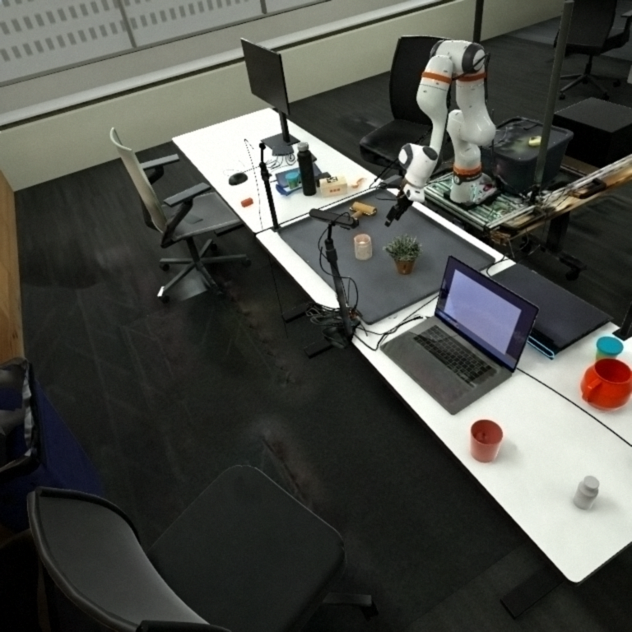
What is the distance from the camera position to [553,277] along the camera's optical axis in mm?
3012

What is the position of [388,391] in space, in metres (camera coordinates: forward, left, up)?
(2.528, -0.371, -0.384)

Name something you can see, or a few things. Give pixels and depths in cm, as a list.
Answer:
- grey laptop (475, 346): 166.1 cm
- red jug (603, 385): 137.5 cm
- black monitor (264, 72): 288.5 cm
- red tumbler (485, 437): 139.3 cm
- black flask (307, 169): 249.9 cm
- green plant (402, 255): 192.3 cm

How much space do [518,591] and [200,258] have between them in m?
2.608

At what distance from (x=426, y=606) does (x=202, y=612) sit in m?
0.867

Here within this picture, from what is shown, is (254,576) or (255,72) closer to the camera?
(254,576)

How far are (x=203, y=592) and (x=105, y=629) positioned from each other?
0.450 meters

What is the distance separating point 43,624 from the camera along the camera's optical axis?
1193mm

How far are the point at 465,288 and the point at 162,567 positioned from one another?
126.6cm

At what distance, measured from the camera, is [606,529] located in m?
1.193

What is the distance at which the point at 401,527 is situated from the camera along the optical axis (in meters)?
2.012

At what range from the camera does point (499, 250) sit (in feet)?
10.742

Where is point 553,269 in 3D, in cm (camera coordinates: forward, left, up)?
(306.7, -146.9, 28.8)

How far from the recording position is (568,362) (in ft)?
5.172

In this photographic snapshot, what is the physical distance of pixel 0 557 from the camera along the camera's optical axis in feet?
4.440

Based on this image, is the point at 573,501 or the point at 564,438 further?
the point at 564,438

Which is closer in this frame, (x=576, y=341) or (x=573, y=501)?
(x=573, y=501)

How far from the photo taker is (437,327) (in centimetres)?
174.5
